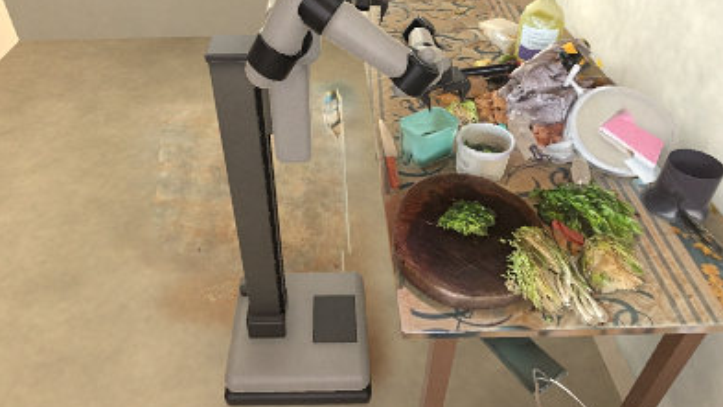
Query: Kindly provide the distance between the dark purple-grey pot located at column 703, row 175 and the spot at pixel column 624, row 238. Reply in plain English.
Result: The vector from the dark purple-grey pot located at column 703, row 175 to the spot at pixel column 624, row 238 has a length of 0.3 m.
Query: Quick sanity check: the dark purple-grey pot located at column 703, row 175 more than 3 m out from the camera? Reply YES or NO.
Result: NO.
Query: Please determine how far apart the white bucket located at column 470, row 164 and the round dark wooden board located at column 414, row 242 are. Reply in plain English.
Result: The Euclidean distance from the white bucket located at column 470, row 164 to the round dark wooden board located at column 414, row 242 measures 0.3 m.
